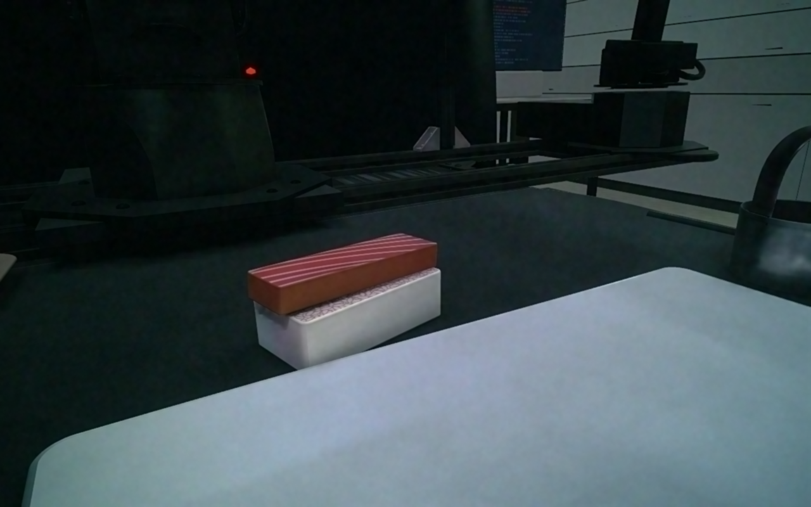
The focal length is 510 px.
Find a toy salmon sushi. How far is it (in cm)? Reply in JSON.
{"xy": [320, 283], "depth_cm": 18.0}
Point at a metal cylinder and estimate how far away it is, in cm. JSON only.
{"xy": [785, 257], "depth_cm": 23.4}
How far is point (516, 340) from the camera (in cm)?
18.9
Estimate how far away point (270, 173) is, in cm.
38.7
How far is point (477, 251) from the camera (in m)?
0.308
